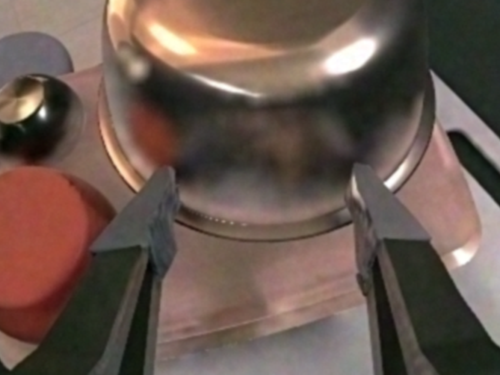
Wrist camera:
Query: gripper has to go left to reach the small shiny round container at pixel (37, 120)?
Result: Yes.
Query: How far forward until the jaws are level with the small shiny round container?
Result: About 55 millimeters.
